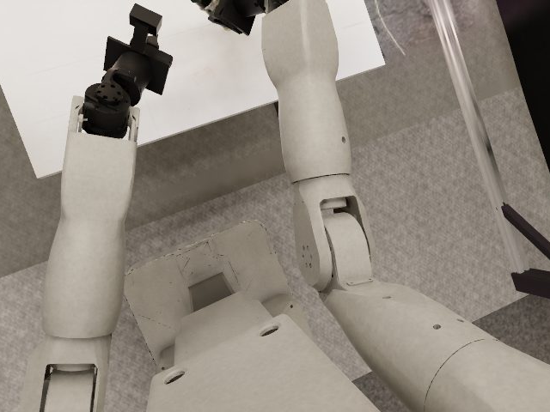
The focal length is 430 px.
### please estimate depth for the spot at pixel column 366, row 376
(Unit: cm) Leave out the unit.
178.9

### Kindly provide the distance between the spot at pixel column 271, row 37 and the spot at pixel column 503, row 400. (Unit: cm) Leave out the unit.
56.2

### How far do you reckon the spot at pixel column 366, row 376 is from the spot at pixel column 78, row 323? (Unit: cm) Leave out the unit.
149.2

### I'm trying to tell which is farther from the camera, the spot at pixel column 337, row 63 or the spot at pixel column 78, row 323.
spot at pixel column 337, row 63

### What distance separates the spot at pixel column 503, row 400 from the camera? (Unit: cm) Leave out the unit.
34.0

